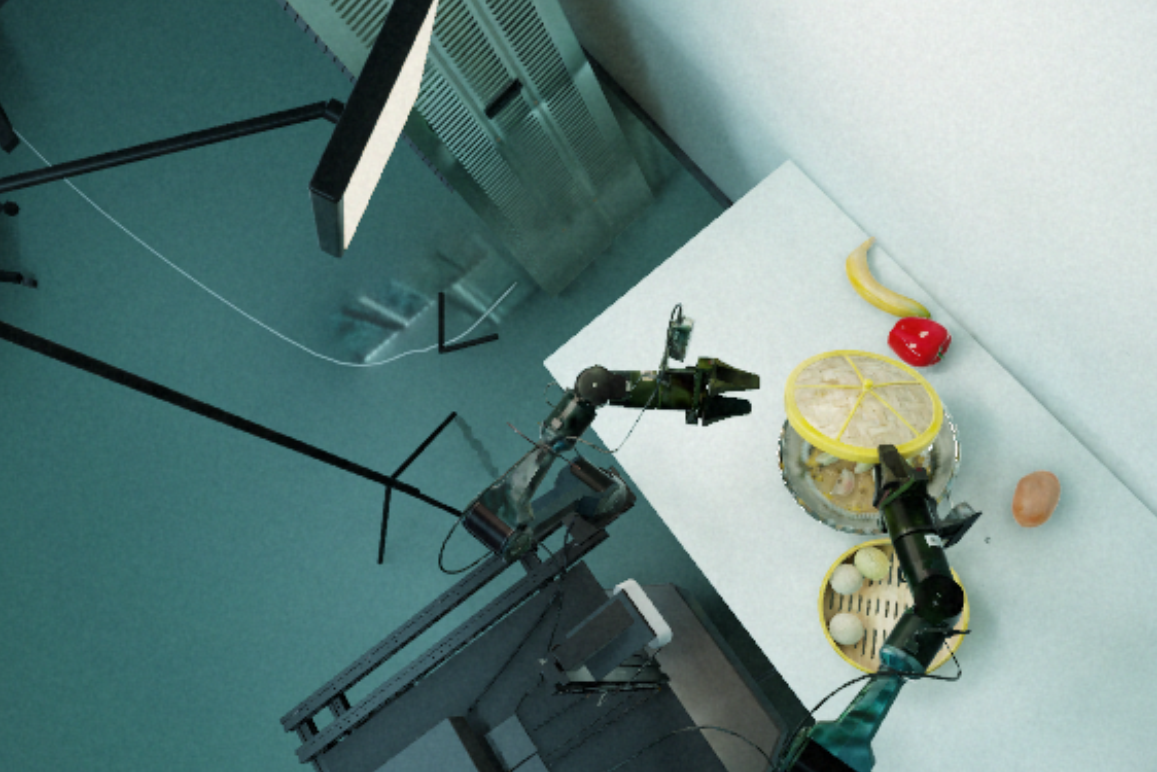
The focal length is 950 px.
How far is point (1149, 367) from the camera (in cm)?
112.8
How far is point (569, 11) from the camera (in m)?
2.595
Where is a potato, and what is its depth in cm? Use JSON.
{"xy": [1044, 488], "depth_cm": 145.2}
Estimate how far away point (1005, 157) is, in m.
1.072
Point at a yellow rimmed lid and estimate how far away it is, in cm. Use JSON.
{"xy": [838, 414], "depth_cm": 134.2}
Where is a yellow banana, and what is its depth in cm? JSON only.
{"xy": [890, 303], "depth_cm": 162.2}
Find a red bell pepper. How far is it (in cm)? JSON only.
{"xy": [917, 332], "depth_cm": 156.6}
